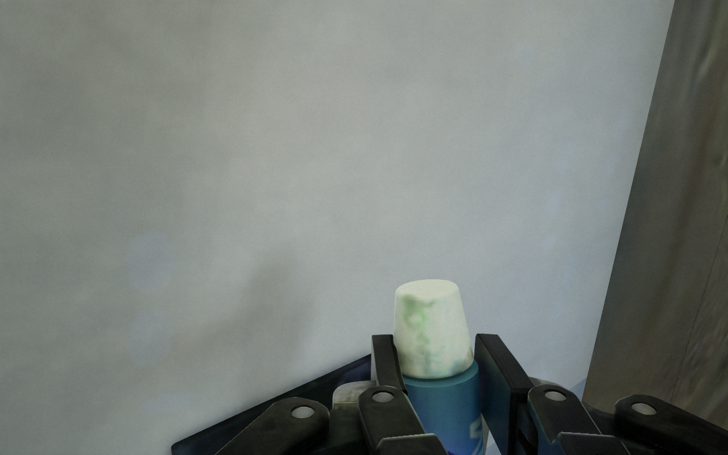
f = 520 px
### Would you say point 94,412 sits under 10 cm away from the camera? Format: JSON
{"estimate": false}

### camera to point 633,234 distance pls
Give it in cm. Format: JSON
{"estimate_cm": 61.6}

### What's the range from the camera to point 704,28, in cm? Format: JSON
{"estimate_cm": 56.6}

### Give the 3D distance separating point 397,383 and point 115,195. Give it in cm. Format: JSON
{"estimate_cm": 10.9}

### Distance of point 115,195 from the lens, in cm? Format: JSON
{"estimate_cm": 16.8}

